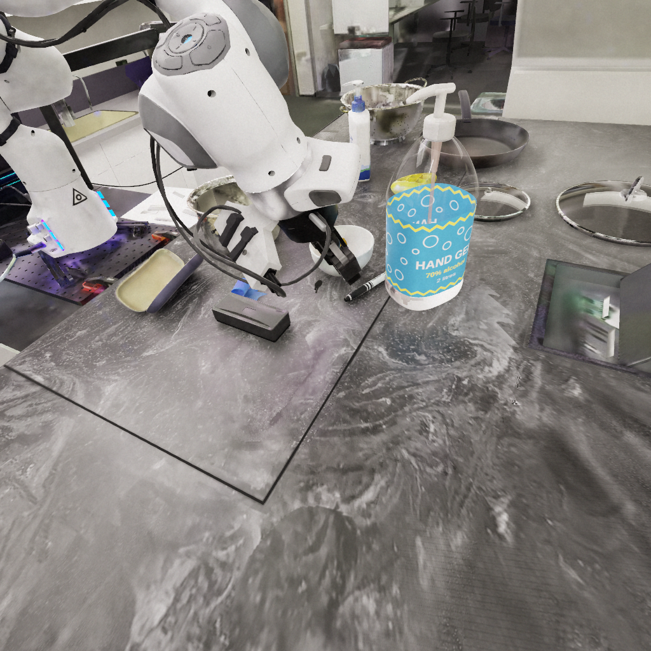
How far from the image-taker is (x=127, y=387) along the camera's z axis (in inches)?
22.37

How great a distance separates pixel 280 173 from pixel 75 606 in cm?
45.9

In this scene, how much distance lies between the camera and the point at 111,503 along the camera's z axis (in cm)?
44.6

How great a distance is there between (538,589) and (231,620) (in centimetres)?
27.6

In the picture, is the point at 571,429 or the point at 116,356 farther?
the point at 116,356

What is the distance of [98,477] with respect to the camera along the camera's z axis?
0.470 meters

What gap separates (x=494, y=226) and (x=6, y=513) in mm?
874

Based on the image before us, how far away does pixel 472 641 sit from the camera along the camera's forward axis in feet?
1.084

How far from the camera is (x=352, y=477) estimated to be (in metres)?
0.441

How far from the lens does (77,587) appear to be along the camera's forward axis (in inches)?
15.26

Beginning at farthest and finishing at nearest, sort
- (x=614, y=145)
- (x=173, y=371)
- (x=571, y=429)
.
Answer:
(x=614, y=145)
(x=173, y=371)
(x=571, y=429)

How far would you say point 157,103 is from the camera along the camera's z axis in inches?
14.86

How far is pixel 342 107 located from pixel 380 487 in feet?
3.257

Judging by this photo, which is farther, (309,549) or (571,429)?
(571,429)

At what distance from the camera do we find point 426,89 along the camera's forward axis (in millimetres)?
446

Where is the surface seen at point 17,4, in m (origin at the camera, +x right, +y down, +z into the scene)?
(-0.308, -0.321, 0.396)

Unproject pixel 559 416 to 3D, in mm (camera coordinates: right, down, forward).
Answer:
(280, 108, 472)
